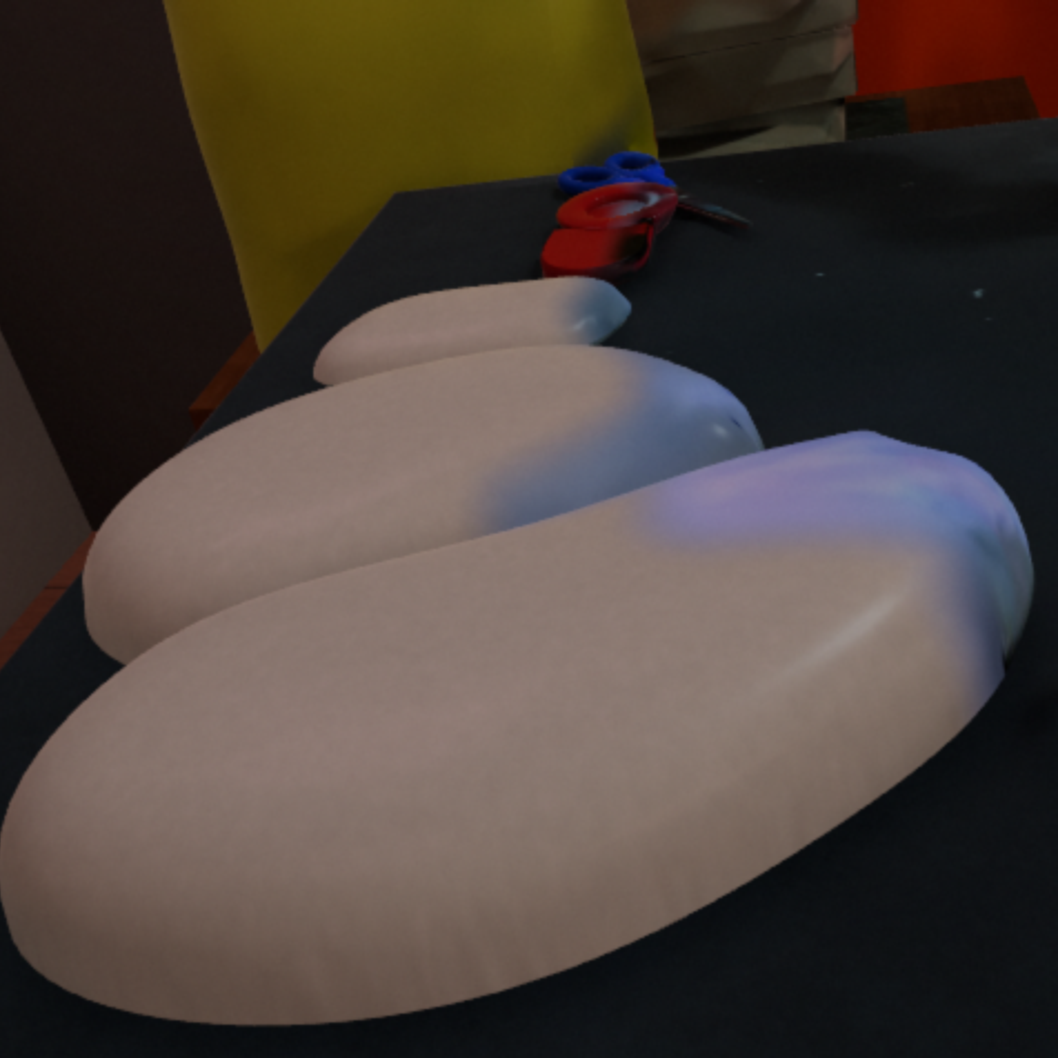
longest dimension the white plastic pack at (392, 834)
27.1 cm.
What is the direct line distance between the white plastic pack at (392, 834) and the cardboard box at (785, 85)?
84.9 cm.
